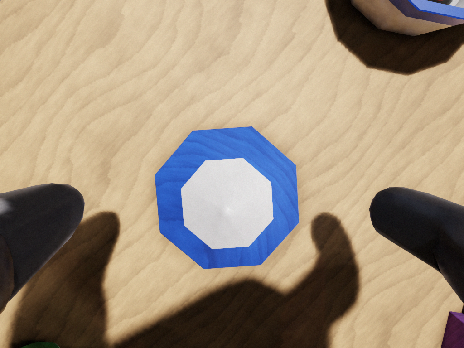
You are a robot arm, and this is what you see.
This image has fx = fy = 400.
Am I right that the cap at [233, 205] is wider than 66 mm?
No

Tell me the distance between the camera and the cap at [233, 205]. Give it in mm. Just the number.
93

